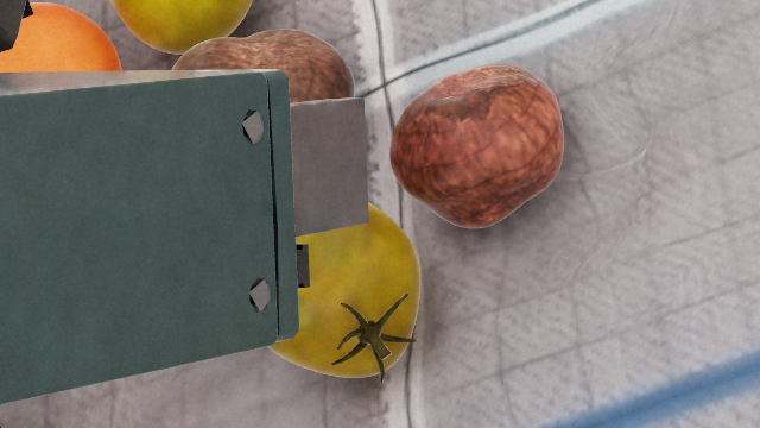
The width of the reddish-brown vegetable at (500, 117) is 36 millimeters.
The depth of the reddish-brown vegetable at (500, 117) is 608 millimeters.
